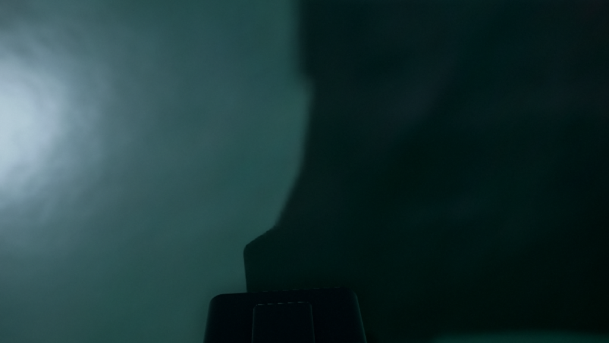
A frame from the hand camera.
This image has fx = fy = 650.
Say the depth of the spot at pixel (292, 329). A rough figure will do.
10 centimetres
Less than 7.2 centimetres from the camera: is that where the spot at pixel (239, 293) is? Answer yes or no.
No
How far is the spot at pixel (343, 337) from me, looking through this camera? A rough figure will do.
10 centimetres
Estimate depth: the spot at pixel (354, 310). A rough figure will do.
11 centimetres
Quick one: depth of the spot at pixel (276, 312)? A rough figure will do.
10 centimetres
